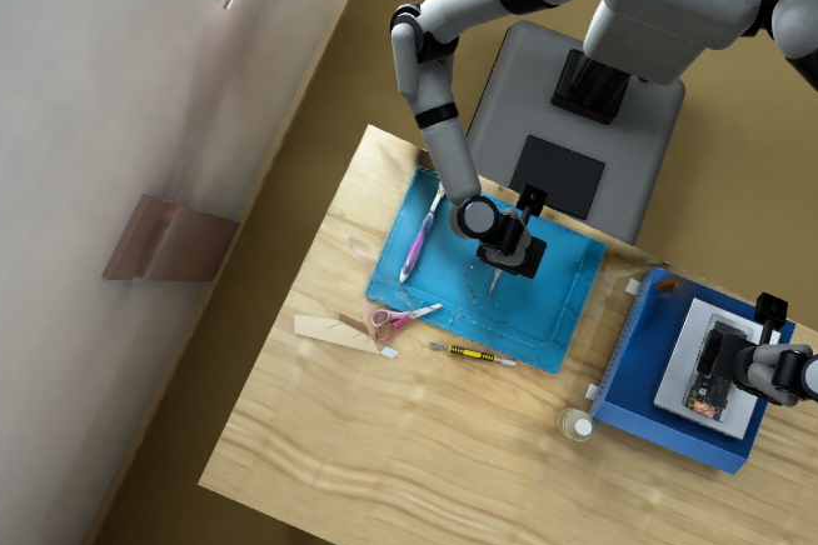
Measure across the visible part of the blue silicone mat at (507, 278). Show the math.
True size ≈ 36.0 cm
Endpoints: (390, 230), (582, 309)
Size in the image = sqrt((582 - 390)^2 + (309 - 230)^2) = 208 px
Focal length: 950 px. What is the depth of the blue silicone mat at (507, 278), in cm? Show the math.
Distance = focal length * true size / size in the image = 950 * 36.0 / 208 = 164.4 cm
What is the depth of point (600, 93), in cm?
216.2
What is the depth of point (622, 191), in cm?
229.4
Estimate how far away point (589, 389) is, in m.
1.61
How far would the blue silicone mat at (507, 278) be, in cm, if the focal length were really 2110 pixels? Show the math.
Distance = focal length * true size / size in the image = 2110 * 36.0 / 208 = 365.2 cm
